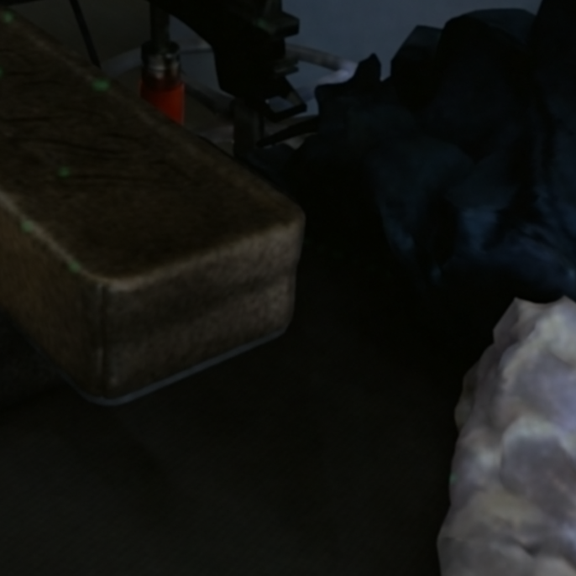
What's the range from the camera to the brown rectangular block @ x=105, y=248?
Around 17.3 cm
What's the range from the camera to the point at x=263, y=9?
Around 42.0 cm
What's the range from the camera to the point at x=186, y=319?
Around 18.1 cm
What's the range from the camera to the point at x=43, y=79?
Around 22.8 cm
What's the range from the camera to the point at x=383, y=206?
Around 21.9 cm
What's the range from the camera to the point at x=384, y=453?
Around 21.9 cm
